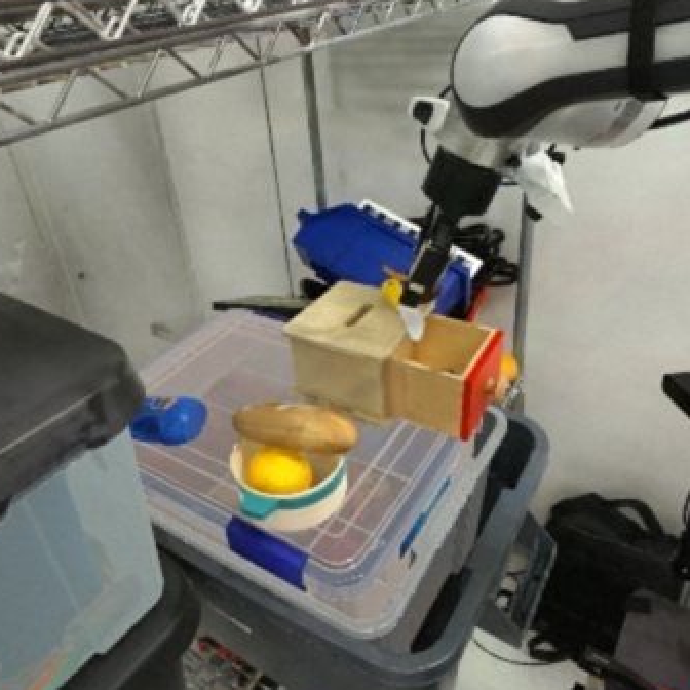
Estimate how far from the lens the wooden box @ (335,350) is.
28.3 inches

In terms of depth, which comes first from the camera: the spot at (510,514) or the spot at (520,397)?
the spot at (510,514)

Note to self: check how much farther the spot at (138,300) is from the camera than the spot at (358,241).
24.8 inches

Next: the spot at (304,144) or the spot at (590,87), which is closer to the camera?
the spot at (590,87)

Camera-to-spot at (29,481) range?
15.5 inches

